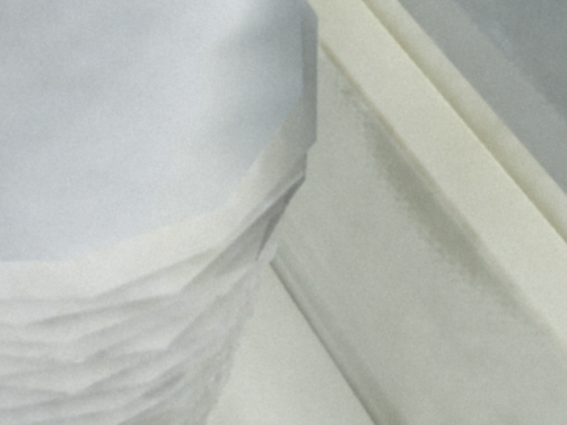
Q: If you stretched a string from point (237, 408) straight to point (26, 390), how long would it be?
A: 0.17 meters.
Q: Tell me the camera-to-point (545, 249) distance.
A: 0.26 meters.
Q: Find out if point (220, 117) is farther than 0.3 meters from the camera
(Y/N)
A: N.
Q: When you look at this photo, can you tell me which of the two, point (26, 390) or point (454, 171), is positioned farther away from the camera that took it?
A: Point (454, 171).
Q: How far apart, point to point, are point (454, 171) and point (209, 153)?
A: 0.12 meters.
